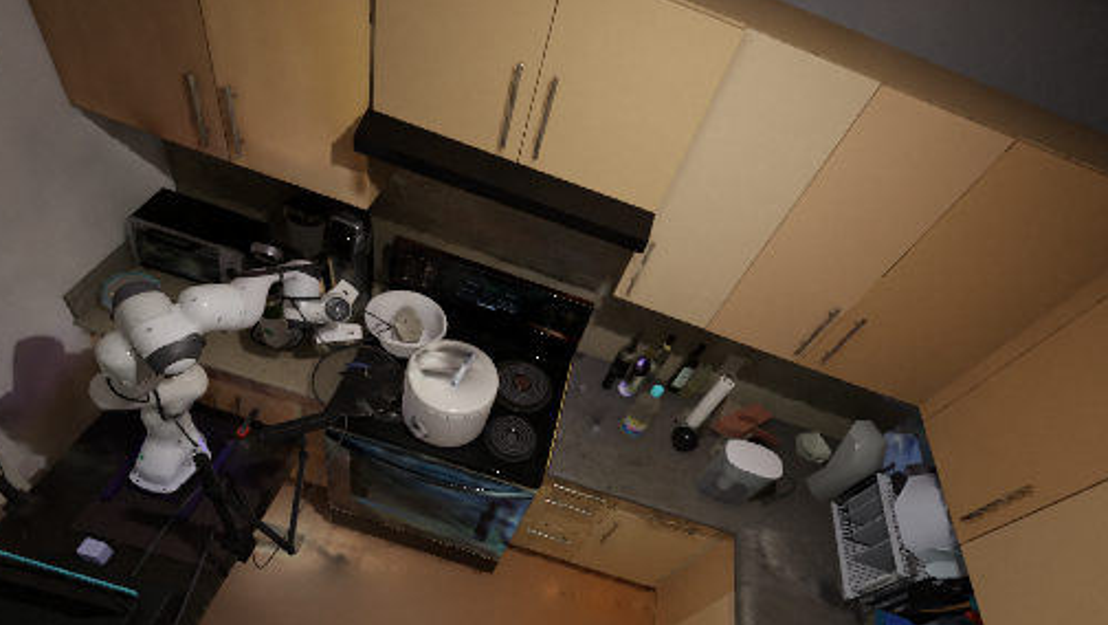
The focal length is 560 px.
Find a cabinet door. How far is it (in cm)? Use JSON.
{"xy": [766, 89], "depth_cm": 120.4}
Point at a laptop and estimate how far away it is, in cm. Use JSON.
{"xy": [31, 617], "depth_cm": 133.2}
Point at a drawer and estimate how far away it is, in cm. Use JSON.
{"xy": [572, 513], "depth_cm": 222.7}
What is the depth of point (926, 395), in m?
1.747
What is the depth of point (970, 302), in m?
1.477
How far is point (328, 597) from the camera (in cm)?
234.3
